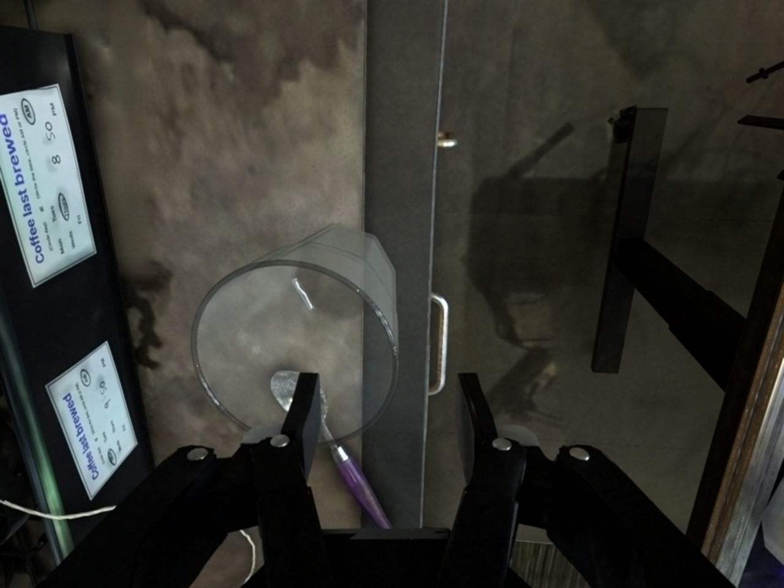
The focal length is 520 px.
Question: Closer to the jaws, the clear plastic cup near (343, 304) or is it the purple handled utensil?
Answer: clear plastic cup

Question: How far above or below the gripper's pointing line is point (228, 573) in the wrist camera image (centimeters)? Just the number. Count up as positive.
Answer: -29.0

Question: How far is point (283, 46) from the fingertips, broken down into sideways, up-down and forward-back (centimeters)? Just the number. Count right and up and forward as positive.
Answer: [-5.9, 12.3, 16.0]

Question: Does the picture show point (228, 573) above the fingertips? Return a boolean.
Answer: False

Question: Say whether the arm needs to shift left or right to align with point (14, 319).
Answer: left

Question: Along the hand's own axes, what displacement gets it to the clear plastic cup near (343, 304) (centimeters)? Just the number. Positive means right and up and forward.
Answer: [-3.1, -3.0, 15.2]

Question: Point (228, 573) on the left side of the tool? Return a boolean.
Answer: True

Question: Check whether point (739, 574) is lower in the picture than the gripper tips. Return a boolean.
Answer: True

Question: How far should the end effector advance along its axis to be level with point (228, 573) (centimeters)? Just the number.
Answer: 16.9

